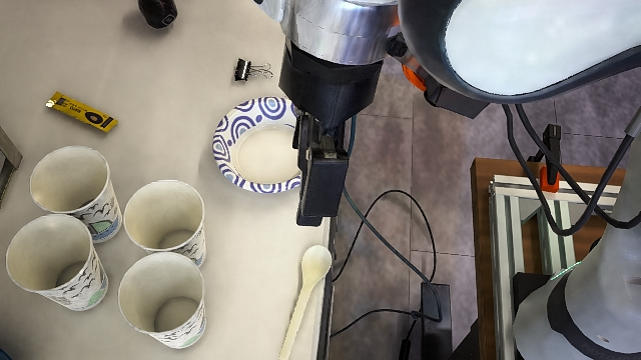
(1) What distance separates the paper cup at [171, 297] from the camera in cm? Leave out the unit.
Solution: 71.9
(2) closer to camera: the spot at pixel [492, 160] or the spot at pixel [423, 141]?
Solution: spot at pixel [492, 160]
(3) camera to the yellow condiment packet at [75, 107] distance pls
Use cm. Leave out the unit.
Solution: 85.5
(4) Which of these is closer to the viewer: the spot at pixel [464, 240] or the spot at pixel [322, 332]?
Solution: spot at pixel [322, 332]
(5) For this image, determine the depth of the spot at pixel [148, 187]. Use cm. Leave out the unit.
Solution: 68.1
